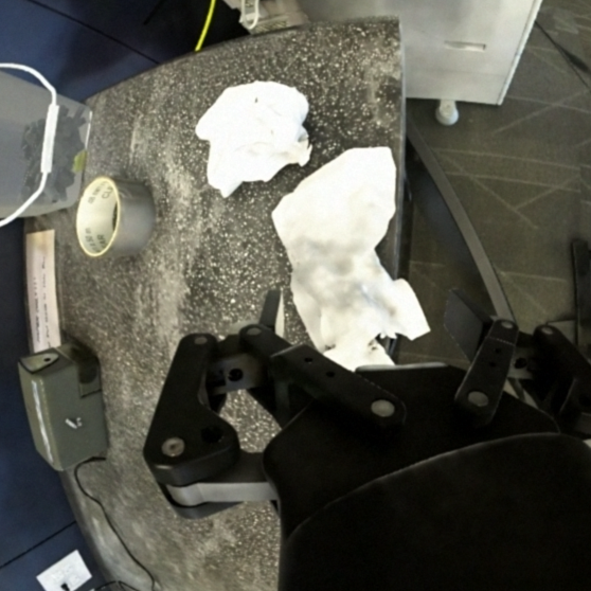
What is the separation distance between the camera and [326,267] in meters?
0.19

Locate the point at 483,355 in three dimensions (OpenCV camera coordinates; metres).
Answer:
(0.058, 0.019, 0.090)

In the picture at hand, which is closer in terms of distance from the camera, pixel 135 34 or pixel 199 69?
pixel 199 69

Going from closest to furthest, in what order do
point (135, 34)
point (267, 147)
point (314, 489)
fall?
point (314, 489) < point (267, 147) < point (135, 34)

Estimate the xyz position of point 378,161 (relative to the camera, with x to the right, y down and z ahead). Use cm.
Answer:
(5.9, -9.6, 21.9)

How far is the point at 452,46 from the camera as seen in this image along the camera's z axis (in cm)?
58.2

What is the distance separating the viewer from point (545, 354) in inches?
4.15

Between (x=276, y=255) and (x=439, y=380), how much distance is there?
0.650ft

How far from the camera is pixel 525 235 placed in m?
0.88

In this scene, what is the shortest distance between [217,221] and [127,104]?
0.22 m

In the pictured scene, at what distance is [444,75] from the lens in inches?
28.62

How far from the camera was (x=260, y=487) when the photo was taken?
0.07 m

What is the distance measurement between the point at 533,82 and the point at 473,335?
4.098ft

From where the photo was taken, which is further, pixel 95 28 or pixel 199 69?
pixel 95 28

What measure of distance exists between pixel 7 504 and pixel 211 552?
0.48 meters

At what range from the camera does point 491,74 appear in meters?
0.65

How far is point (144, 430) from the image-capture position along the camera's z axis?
0.37 m

